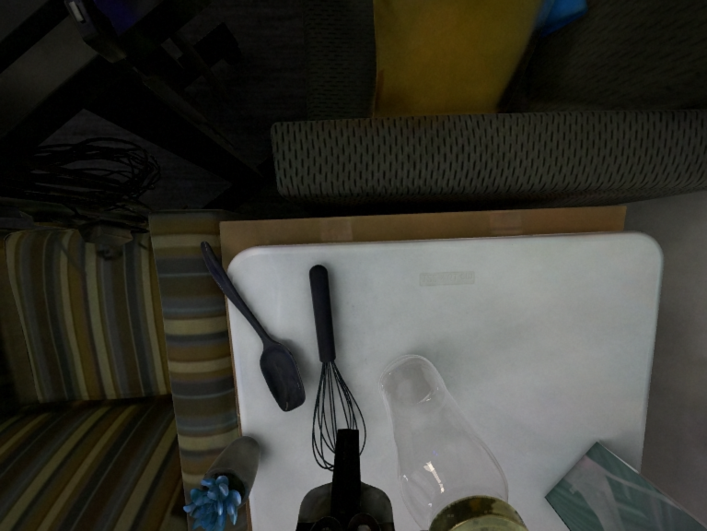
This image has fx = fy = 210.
<question>Looking at this photo, what's the depth of the dark spoon seen at (284, 367), in centimeters?</question>
<answer>28.9 centimeters</answer>
<question>How far is the blue succulent seen at (208, 504) from me, looking through this camera, in centimeters?</question>
<answer>23.9 centimeters</answer>
<question>How much extra distance from the camera does the black whisk seen at (325, 330) have compared with the clear jar seen at (436, 434), in centimeters?</question>
<answer>8.9 centimeters</answer>
<question>At what distance from the camera does point (392, 64) appear, in centimeters?</question>
<answer>36.8 centimeters</answer>
<question>Is point (305, 505) more distant from the camera than 5 centimeters?</question>
<answer>yes</answer>
<question>I want to know how far the dark spoon seen at (284, 367) is from the black whisk seen at (325, 330). Give it in centimeters.</question>
<answer>8.9 centimeters</answer>
<question>State how much farther from the camera point (215, 39) is than point (654, 123). Give it in centimeters.</question>
<answer>45.8 centimeters</answer>
